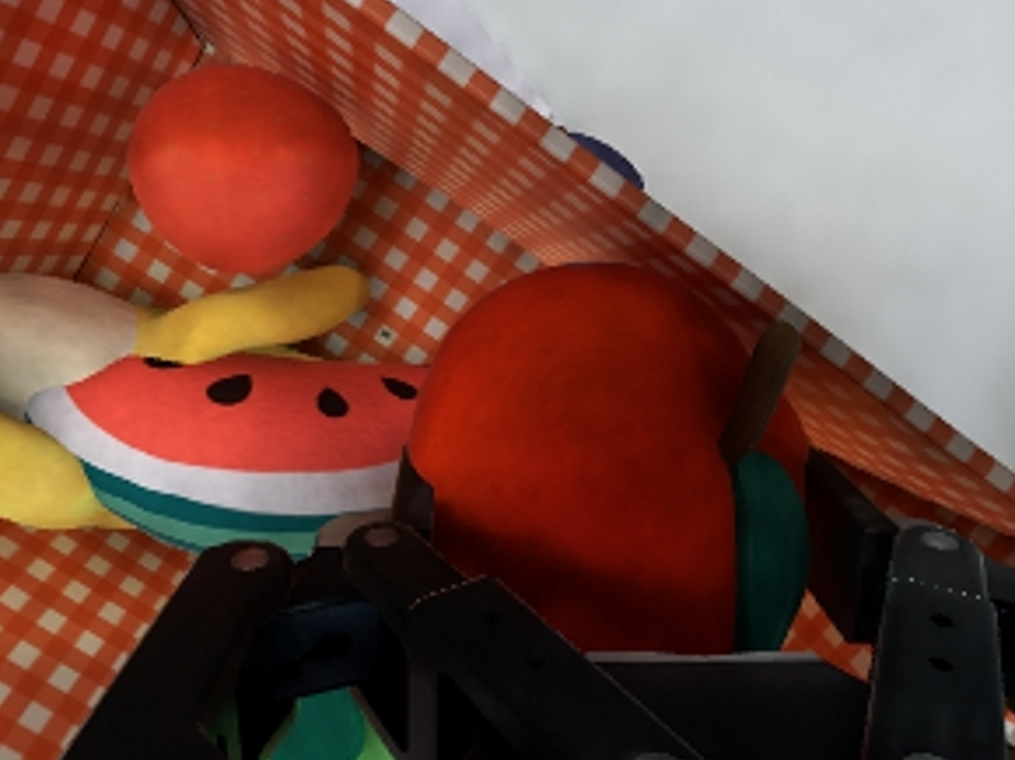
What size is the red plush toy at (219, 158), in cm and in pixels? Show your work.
Actual size ≈ 5.0 cm
Edges: (137, 117), (339, 218)
Size in the image = sqrt((339 - 137)^2 + (218 - 117)^2) = 226 px
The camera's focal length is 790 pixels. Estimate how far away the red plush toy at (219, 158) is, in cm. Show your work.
Distance = focal length * actual size / size in the image = 790 * 5.0 / 226 = 17.5 cm
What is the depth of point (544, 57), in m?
0.23
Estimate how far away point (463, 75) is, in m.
0.13
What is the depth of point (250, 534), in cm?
18.1
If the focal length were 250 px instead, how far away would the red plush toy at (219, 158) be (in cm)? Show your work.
Distance = focal length * actual size / size in the image = 250 * 5.0 / 226 = 5.5 cm
